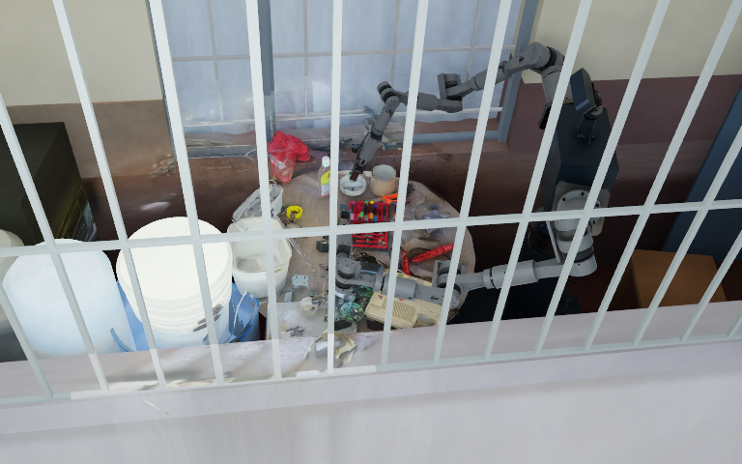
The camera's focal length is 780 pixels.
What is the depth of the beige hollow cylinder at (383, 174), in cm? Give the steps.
True size ~ 11.2 cm
Edges: (382, 195), (384, 164)
Size in the image = sqrt((384 - 382)**2 + (195 - 164)**2) = 31 px
Depth = focal length * true size / size in the image = 780 * 11.2 / 31 = 281.8 cm
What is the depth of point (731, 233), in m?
3.493
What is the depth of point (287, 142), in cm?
280.2
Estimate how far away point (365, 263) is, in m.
2.471
